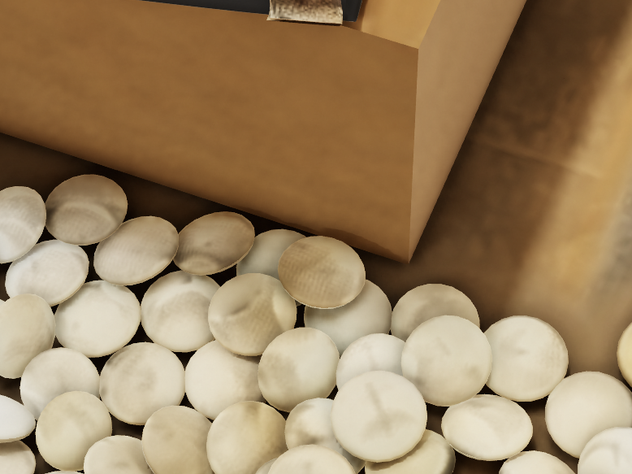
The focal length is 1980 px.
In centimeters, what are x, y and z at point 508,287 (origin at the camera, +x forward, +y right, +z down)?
(103.0, 10.0, 2.6)

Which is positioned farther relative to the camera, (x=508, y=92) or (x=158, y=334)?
(x=508, y=92)

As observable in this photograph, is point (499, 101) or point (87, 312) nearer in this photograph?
point (87, 312)

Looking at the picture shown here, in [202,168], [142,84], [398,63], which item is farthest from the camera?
[202,168]

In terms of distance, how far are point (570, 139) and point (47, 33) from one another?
0.294m

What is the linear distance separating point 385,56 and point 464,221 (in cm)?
21.8

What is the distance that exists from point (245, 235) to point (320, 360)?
0.263ft

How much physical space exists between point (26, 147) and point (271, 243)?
151mm

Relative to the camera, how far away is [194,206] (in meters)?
1.054

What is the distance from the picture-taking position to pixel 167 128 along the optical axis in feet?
3.253

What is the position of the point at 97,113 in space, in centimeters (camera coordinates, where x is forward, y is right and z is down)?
(100.5, -11.1, -6.3)

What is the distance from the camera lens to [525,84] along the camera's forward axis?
3.537 feet

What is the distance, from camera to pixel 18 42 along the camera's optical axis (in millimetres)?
964

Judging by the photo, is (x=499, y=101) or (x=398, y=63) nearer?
(x=398, y=63)

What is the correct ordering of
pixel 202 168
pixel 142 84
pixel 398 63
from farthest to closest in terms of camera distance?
pixel 202 168 > pixel 142 84 > pixel 398 63

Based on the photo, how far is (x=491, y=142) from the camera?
106.4 centimetres

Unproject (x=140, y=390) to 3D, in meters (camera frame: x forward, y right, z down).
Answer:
(0.993, -0.088, 0.077)

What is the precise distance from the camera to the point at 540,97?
1074 millimetres

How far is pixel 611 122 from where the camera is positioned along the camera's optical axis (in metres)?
1.067

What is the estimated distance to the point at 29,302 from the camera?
995mm

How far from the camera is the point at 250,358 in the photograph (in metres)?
1.000

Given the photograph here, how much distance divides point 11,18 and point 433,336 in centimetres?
25.8
